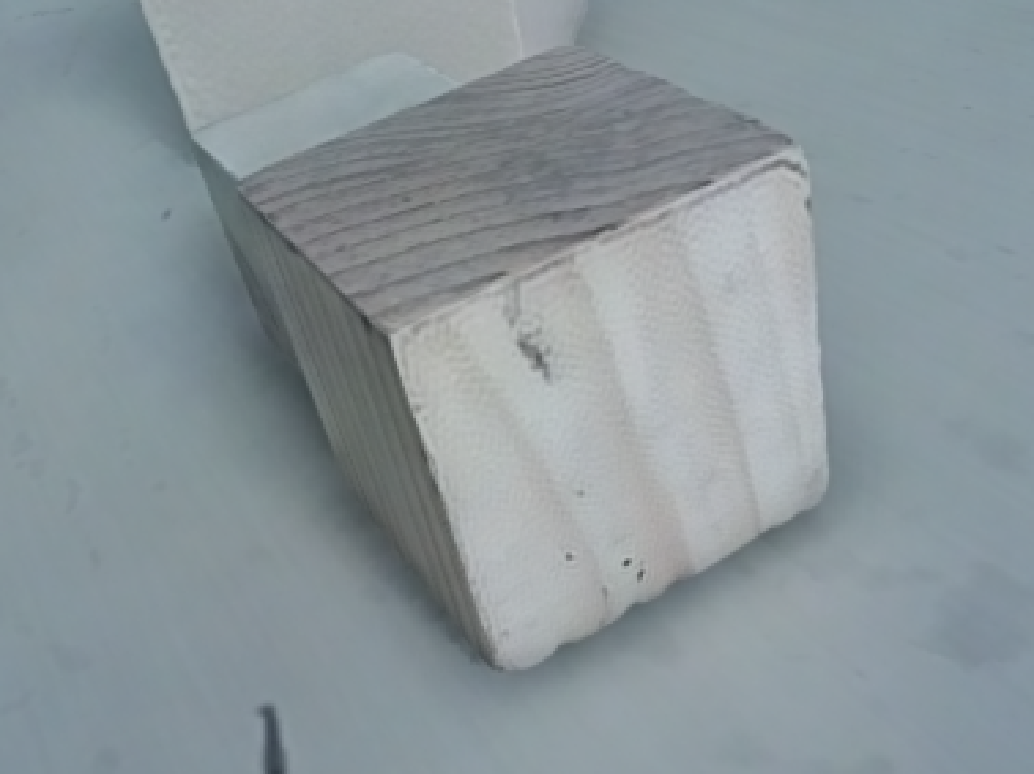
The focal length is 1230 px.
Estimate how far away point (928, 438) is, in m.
0.164
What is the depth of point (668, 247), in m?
0.124
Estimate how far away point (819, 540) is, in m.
0.153
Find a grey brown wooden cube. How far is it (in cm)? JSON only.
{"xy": [499, 255], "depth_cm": 12.1}
